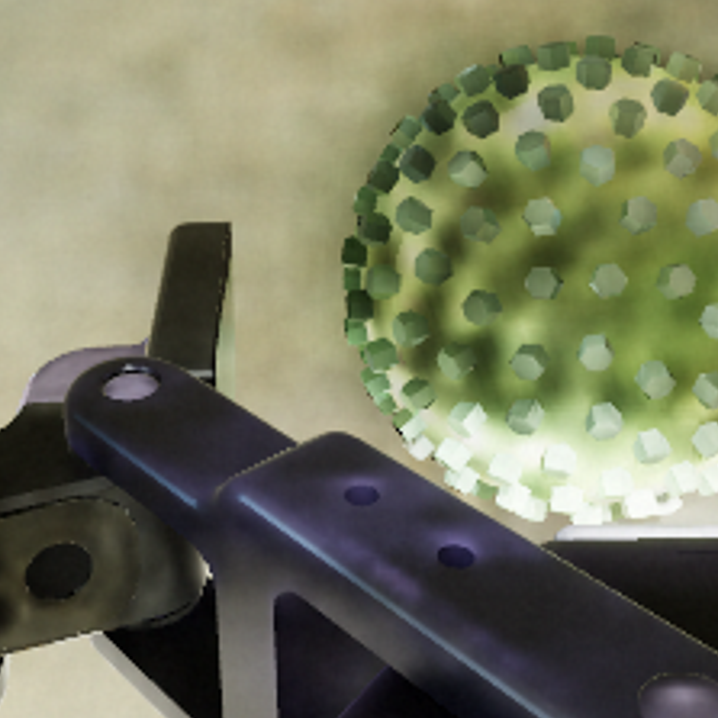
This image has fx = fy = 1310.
**What's the range from the camera to the green spiky ball at (x=626, y=368)? Use a full sentence.**
The green spiky ball at (x=626, y=368) lies at roughly 6.3 inches from the camera.

**closest to cam between the spot at pixel (x=301, y=107) and the spot at pixel (x=687, y=198)? Use a full sentence.**
Weighing the spot at pixel (x=301, y=107) against the spot at pixel (x=687, y=198) for camera distance, the nearer is the spot at pixel (x=687, y=198).

**I want the one farther from the camera, the spot at pixel (x=600, y=661) or the spot at pixel (x=626, y=368). Use a full sentence.**
Between the spot at pixel (x=600, y=661) and the spot at pixel (x=626, y=368), the more distant from the lens is the spot at pixel (x=626, y=368).

**Range to the spot at pixel (x=539, y=278)? Use a full sentence.**
Measured from the camera, the spot at pixel (x=539, y=278) is 6.1 inches away.

**distance camera the spot at pixel (x=700, y=107)
Use a full sentence.**
The range from the camera to the spot at pixel (x=700, y=107) is 6.4 inches.

